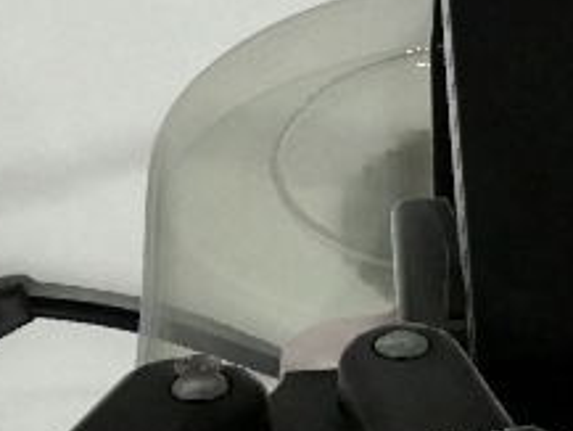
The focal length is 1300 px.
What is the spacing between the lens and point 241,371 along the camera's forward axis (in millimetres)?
117

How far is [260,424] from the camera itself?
0.369ft

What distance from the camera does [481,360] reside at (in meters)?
0.126

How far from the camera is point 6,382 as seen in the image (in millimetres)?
354

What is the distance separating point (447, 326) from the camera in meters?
0.128

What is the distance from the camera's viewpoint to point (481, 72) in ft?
0.470

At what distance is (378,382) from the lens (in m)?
0.113

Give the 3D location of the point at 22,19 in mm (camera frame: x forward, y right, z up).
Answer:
(227, -44, 33)

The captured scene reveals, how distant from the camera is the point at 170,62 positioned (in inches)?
9.28

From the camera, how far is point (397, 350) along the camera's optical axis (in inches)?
4.62
